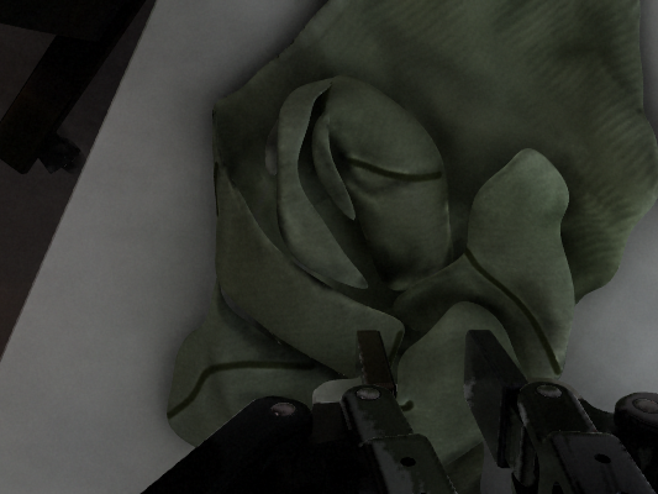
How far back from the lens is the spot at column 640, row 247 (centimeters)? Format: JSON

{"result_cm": 31}

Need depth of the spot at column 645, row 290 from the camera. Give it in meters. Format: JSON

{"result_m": 0.31}

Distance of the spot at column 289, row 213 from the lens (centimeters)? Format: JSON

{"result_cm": 25}

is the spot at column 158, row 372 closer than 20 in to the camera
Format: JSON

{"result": true}

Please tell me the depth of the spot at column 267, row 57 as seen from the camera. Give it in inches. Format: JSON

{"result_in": 11}

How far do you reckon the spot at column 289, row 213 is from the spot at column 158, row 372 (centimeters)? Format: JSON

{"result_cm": 15}

